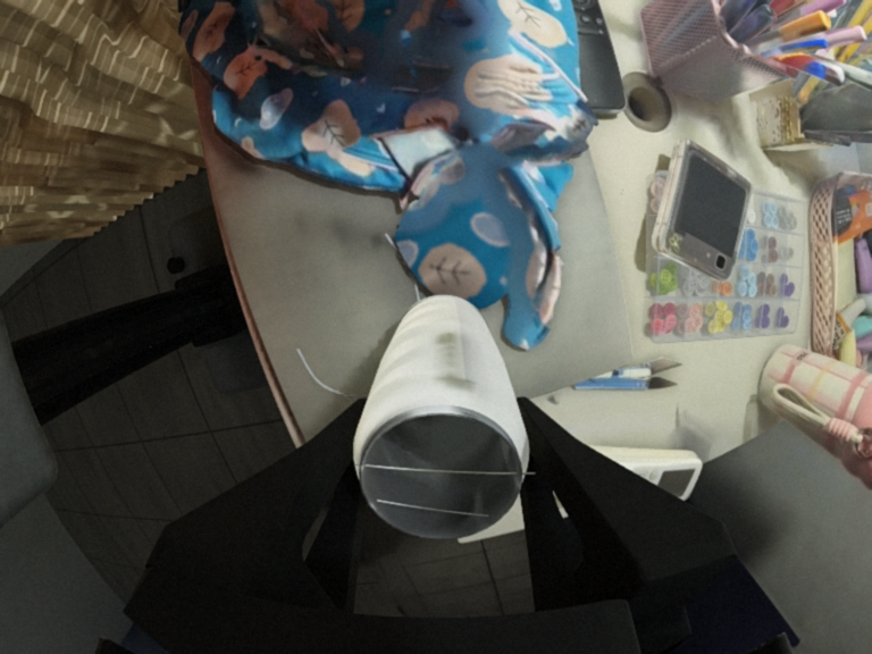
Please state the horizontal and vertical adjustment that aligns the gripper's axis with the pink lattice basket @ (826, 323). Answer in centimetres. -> 39.7 cm right, 3.2 cm down
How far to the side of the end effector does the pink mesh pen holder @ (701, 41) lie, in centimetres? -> 16.5 cm right
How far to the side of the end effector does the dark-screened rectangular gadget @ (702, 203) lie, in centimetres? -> 18.2 cm right
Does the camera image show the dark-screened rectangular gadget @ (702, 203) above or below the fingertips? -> above
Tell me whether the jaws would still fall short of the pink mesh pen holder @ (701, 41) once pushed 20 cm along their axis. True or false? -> false
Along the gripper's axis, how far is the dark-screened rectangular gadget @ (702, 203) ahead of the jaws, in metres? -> about 0.136 m
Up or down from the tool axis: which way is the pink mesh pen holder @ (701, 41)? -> up
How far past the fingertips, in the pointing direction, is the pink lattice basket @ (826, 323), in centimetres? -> about 12.4 cm
